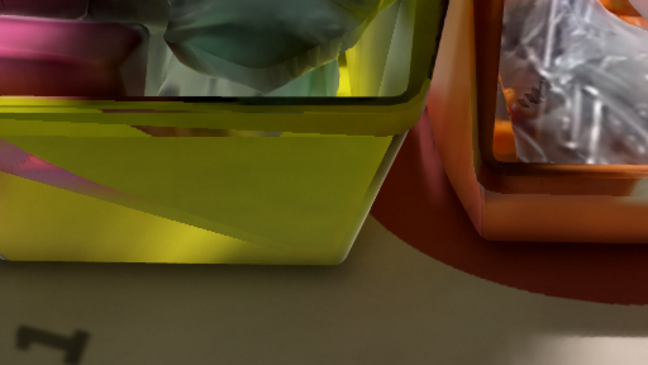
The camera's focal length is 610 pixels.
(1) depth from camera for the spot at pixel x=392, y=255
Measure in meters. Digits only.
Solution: 0.207
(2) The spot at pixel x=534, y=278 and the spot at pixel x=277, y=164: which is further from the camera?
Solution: spot at pixel x=534, y=278
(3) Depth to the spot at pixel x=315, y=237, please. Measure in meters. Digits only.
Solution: 0.186
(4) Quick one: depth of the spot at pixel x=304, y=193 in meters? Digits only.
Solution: 0.165
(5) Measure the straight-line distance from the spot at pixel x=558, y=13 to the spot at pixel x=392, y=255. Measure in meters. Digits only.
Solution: 0.125
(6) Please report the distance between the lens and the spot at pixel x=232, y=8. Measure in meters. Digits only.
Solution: 0.134
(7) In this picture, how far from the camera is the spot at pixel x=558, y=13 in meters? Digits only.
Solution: 0.247
